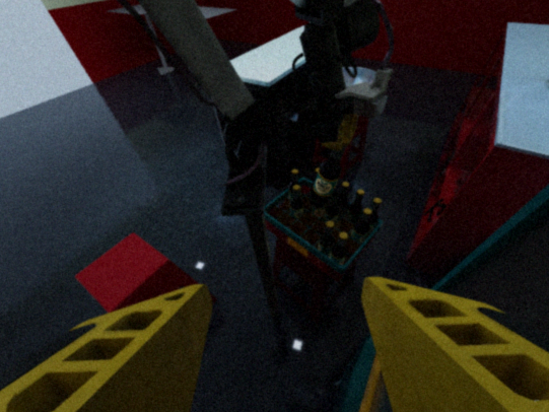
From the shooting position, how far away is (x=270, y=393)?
36.77 inches

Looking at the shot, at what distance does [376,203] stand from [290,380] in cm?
86.9

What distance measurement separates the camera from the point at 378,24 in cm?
38.6

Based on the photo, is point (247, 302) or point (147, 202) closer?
point (247, 302)

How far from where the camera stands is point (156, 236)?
62.61 inches

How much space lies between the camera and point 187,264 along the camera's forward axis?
1421mm

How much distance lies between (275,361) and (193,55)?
3.857ft

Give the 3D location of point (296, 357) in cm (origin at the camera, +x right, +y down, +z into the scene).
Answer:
(11.4, 73.5, 101.7)

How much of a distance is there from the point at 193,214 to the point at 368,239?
4.316 ft

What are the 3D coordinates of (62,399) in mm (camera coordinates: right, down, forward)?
(-46, 43, 49)

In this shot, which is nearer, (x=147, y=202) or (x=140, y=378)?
(x=140, y=378)

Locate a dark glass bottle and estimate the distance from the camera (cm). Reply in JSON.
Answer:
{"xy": [317, 200], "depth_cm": 59.0}

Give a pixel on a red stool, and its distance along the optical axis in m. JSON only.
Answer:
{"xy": [307, 270], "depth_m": 0.904}

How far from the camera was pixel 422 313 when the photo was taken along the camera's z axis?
0.217 ft

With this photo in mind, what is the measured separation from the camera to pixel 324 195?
1.860 feet

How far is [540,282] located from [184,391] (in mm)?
414

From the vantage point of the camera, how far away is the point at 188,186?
1.936 metres

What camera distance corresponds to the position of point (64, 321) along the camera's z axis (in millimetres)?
1239

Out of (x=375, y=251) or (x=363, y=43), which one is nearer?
(x=363, y=43)
